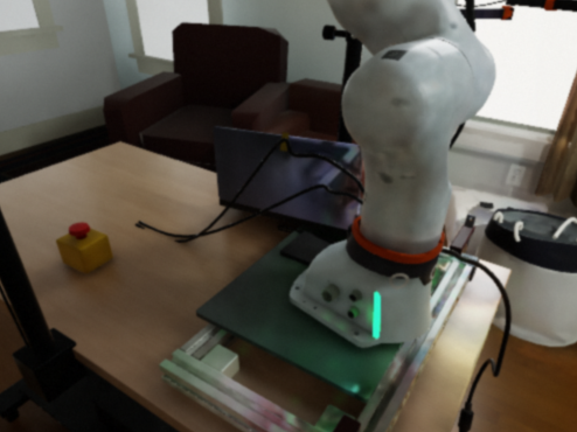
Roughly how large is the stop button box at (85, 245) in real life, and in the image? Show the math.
Real size ~ 9.7 cm
Edges: (61, 258), (107, 235)
Size in pixels = sqrt((107 - 61)**2 + (258 - 235)**2) = 51 px
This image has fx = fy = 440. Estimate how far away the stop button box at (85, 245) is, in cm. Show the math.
Distance from the camera = focal length * real size / size in pixels = 440 * 9.7 / 51 = 83.7 cm
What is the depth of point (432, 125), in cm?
42.6
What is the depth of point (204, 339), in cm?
67.0
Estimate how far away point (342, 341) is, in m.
0.646
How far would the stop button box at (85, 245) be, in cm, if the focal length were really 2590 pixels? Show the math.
Distance from the camera = focal length * real size / size in pixels = 2590 * 9.7 / 51 = 492.6 cm
